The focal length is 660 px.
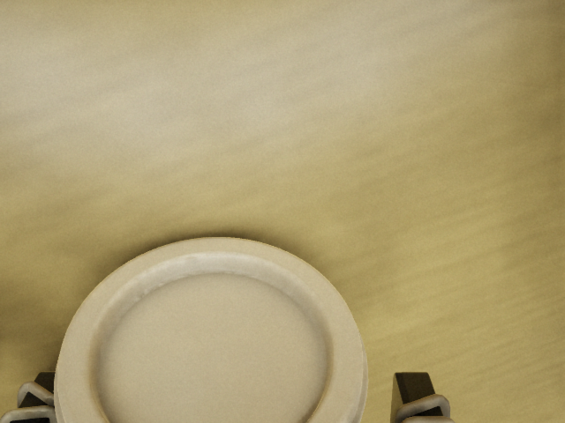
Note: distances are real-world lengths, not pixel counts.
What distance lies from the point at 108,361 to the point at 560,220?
10.4cm

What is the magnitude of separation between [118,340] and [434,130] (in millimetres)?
70

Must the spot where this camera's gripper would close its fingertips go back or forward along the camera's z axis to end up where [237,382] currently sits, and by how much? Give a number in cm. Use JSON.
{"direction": "back", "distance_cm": 3.3}

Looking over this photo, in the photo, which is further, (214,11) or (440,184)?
(440,184)

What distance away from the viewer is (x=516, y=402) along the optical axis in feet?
0.638

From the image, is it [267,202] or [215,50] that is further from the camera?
[267,202]

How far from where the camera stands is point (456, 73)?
0.391ft

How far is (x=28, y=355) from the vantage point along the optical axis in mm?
134

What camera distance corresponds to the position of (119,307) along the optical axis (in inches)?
4.54

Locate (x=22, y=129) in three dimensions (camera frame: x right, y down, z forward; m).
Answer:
(-0.041, -0.013, 0.105)

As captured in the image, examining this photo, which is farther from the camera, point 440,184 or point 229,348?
point 440,184

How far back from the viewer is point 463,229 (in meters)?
0.144

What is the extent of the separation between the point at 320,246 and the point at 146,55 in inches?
2.16

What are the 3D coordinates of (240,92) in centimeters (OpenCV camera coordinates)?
(-0.7, -2.0, 11.0)

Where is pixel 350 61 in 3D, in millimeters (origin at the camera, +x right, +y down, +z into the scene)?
(12, -26, 112)

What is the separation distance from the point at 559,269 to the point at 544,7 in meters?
0.071

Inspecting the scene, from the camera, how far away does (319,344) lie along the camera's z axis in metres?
0.113

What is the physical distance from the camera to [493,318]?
167mm

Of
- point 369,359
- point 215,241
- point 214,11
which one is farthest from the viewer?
point 369,359

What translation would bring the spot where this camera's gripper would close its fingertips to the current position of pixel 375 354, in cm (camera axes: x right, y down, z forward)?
(3.2, -0.4, 2.3)

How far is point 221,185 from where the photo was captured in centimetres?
12.1

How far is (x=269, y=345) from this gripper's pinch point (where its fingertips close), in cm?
3.3

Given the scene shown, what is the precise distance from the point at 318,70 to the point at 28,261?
6.3 cm

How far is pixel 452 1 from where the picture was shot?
0.362ft

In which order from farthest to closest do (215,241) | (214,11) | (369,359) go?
1. (369,359)
2. (215,241)
3. (214,11)

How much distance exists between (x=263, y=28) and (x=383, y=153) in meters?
0.036

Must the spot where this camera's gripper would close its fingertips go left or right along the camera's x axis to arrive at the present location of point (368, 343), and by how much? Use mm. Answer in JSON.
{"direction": "right", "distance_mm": 30}
